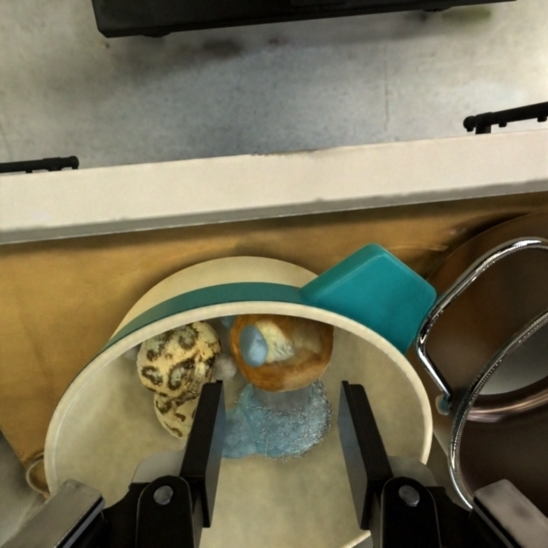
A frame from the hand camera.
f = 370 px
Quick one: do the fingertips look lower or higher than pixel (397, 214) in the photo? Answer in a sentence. The fingertips are lower in the photo.
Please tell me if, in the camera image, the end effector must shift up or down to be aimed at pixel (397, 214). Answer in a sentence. In my own camera frame, to point at pixel (397, 214) I have to go up.
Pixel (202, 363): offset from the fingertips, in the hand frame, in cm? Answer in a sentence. For the jaws to reach pixel (202, 363), they need to travel 2.9 cm left, 1.2 cm up and 0.6 cm forward.
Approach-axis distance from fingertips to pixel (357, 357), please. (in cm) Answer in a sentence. Measured along the approach axis, the fingertips are short of pixel (357, 357) by 3.5 cm.
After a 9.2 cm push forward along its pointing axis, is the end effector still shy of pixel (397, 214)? No.
